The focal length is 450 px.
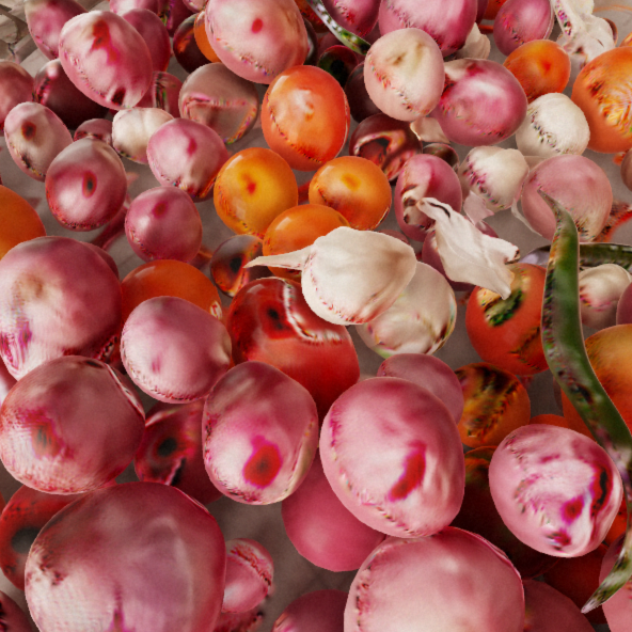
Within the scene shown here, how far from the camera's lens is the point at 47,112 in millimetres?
230

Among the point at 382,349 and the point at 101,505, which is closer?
the point at 101,505

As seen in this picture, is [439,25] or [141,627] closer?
[141,627]

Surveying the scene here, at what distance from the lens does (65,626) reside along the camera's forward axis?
0.114 meters

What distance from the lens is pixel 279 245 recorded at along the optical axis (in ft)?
0.611

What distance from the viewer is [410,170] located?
20.9 centimetres

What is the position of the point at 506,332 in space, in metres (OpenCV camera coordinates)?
(0.073, 0.006, 0.171)

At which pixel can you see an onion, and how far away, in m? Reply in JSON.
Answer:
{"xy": [252, 15], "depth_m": 0.201}

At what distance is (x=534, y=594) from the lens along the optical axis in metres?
0.146

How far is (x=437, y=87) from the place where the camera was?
8.03 inches

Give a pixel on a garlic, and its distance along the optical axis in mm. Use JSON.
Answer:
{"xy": [354, 275], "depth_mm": 146}

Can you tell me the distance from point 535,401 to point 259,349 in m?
0.124

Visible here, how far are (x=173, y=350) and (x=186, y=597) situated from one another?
6.8cm

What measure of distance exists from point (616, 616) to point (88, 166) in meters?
0.254

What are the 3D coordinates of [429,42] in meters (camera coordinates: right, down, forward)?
(0.051, -0.122, 0.198)

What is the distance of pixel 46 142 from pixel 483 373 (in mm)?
235

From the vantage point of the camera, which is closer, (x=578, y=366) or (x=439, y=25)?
(x=578, y=366)

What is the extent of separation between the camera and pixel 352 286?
0.146m

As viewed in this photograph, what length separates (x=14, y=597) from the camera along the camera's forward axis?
6.85 inches
